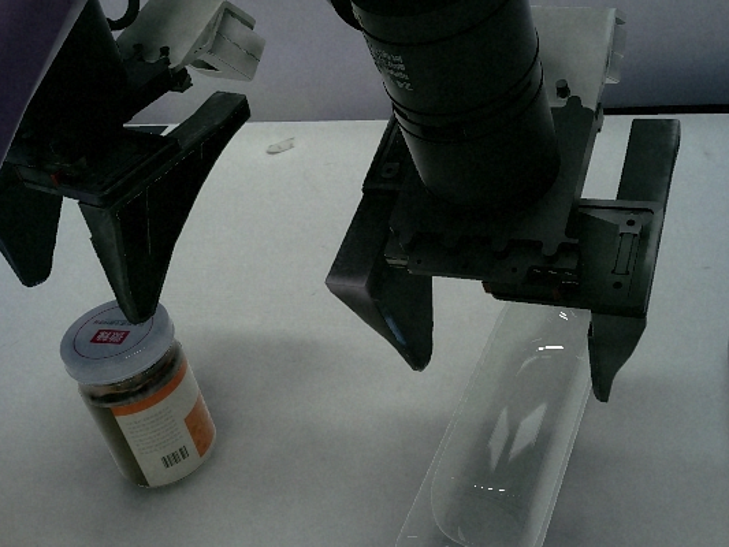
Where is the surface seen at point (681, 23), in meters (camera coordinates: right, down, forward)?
(0.270, -0.213, 0.735)

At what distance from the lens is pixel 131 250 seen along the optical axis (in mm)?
417

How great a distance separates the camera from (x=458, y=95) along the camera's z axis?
0.290 meters

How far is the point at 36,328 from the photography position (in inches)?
26.21

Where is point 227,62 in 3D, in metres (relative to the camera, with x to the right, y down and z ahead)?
(-0.073, -0.113, 0.461)

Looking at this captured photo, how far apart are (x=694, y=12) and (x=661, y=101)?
9.1cm

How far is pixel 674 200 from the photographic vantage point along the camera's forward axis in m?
0.640

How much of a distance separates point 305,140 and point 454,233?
0.512 metres

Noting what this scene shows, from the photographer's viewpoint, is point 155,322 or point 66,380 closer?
point 155,322

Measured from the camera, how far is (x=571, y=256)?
0.328 metres

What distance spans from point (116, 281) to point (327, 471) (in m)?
0.169

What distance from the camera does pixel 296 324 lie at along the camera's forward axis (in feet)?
1.994

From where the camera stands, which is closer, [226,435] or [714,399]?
[714,399]

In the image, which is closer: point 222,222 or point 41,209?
point 41,209

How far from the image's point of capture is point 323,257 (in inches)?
26.31

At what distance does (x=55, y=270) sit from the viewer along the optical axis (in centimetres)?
73.1

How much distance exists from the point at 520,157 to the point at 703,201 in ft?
1.200
